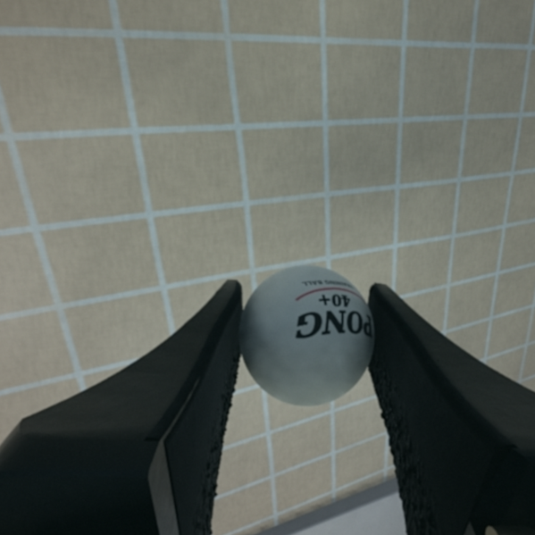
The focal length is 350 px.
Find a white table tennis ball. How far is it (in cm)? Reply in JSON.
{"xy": [326, 324], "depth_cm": 8.8}
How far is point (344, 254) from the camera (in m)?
0.22
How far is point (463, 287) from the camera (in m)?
0.27
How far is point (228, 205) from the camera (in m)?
0.19
